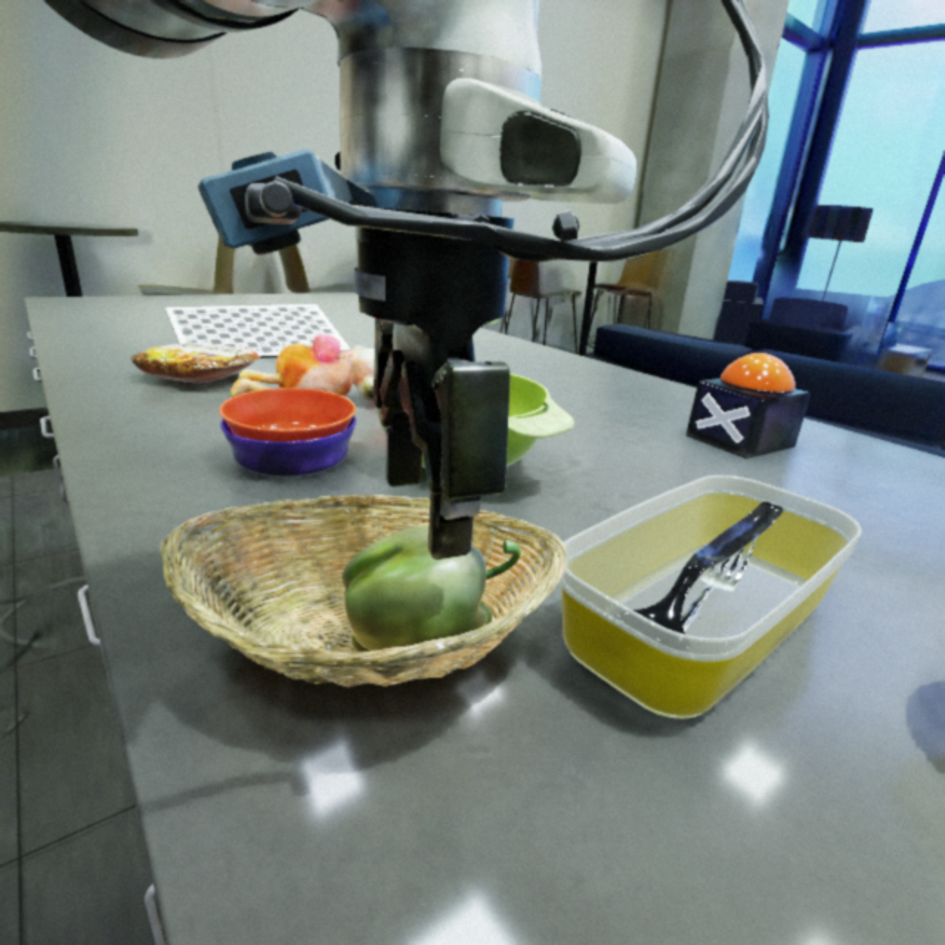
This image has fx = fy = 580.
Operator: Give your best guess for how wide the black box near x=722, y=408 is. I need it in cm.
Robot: 14.4 cm
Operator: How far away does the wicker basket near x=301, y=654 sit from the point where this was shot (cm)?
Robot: 26.9 cm
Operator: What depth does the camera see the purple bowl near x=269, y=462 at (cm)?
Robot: 57.7 cm
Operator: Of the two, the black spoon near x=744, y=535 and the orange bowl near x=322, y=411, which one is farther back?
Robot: The orange bowl
